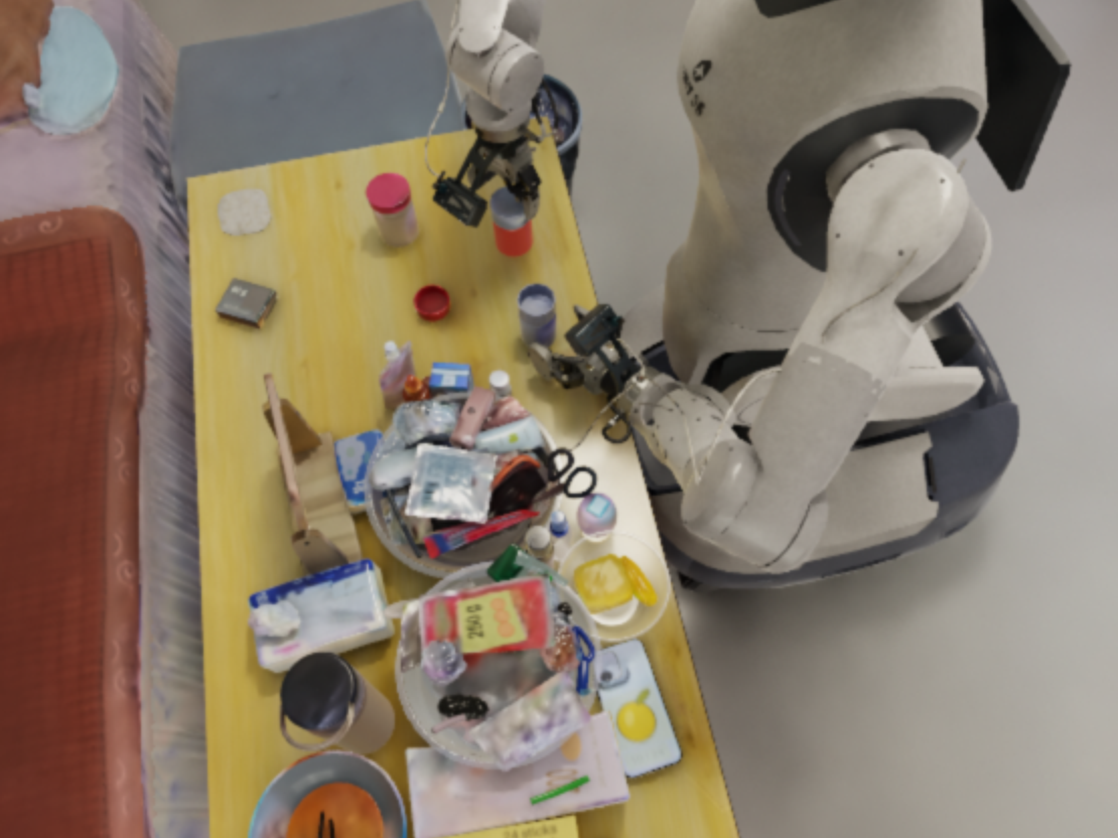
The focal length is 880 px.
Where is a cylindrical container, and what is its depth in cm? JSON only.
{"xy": [542, 307], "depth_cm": 122.2}
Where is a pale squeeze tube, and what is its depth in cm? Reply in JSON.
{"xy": [528, 432], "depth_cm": 113.6}
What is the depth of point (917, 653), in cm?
171.7
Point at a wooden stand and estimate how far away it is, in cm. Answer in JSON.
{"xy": [313, 492], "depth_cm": 118.1}
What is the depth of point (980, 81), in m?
0.795
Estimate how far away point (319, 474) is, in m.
1.192
